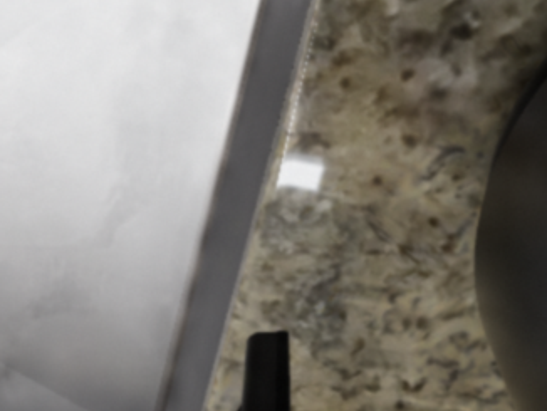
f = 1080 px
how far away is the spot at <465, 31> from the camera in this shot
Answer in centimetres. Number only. 41.5
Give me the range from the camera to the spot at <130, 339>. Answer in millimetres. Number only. 658
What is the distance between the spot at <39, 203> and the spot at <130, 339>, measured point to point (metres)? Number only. 0.104
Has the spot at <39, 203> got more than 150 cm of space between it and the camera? nope
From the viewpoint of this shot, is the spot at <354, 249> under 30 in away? yep
